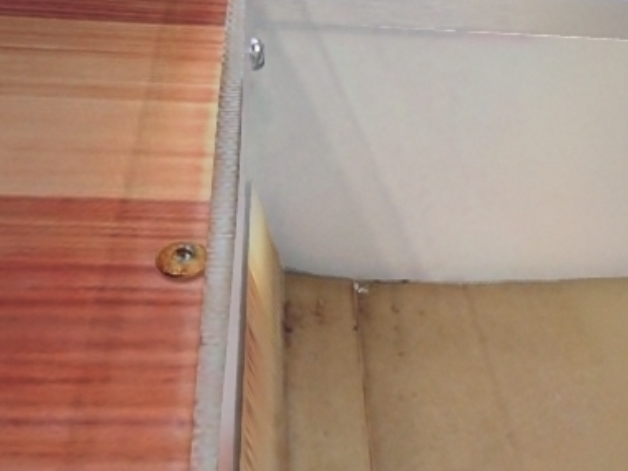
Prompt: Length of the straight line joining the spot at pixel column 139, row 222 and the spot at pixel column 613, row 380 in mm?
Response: 167

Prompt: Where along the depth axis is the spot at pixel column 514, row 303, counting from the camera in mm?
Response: 257

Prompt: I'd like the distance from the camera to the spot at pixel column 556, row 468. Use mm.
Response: 211

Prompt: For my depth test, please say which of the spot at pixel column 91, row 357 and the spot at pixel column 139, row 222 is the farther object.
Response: spot at pixel column 139, row 222

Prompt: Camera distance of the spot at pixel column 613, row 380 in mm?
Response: 233

